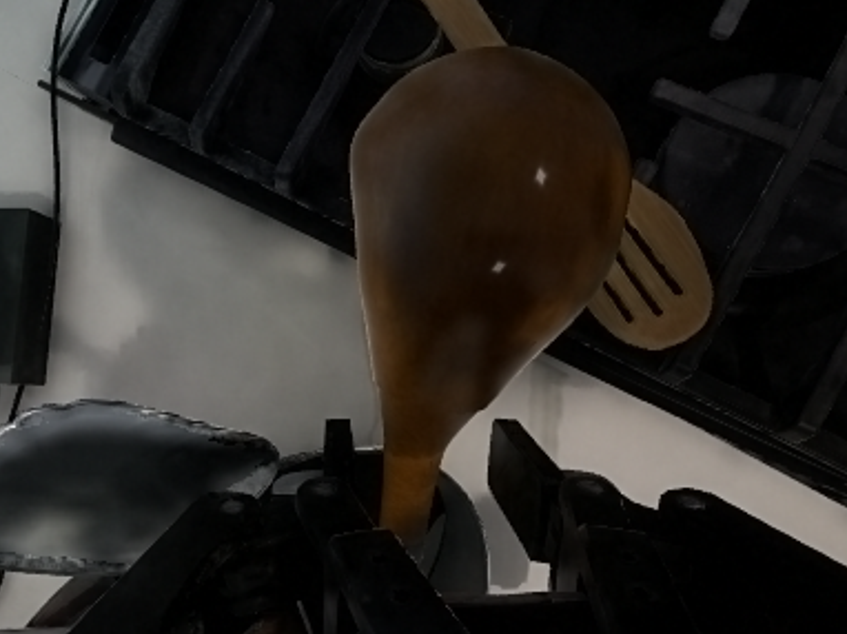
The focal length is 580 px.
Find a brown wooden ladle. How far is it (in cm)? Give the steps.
Pixel: (504, 267)
Opposite edges: (363, 312), (596, 293)
Apparent size = sqrt((596 - 363)**2 + (312 - 293)**2) = 234 px
Real size ~ 5.6 cm
Distance = focal length * real size / apparent size = 580 * 5.6 / 234 = 13.9 cm
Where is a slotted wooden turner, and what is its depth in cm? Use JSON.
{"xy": [648, 207], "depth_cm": 29.4}
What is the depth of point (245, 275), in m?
0.363
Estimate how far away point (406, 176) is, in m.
0.132
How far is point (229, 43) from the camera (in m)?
0.396
